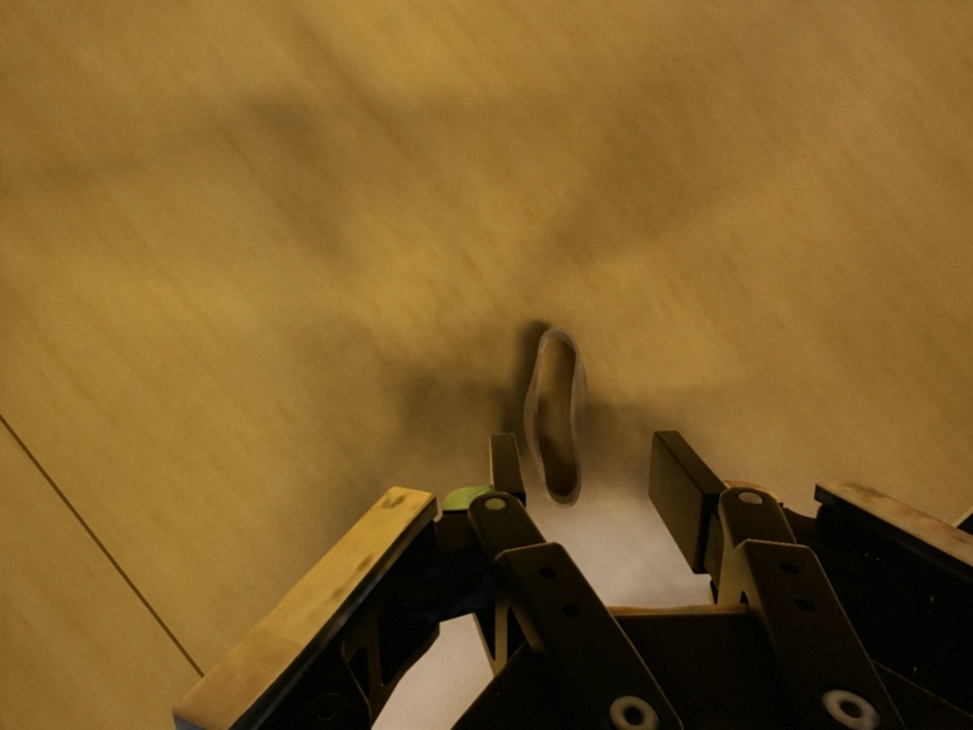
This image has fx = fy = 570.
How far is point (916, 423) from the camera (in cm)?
18.5
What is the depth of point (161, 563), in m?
0.18
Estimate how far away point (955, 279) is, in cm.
18.8
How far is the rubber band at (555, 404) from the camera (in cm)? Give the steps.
Real size ≈ 5.2 cm
Opposite edges: (549, 501), (560, 327)
Apparent size = sqrt((560 - 549)^2 + (501 - 327)^2) = 174 px
Distance = focal length * real size / apparent size = 570 * 5.2 / 174 = 17.0 cm
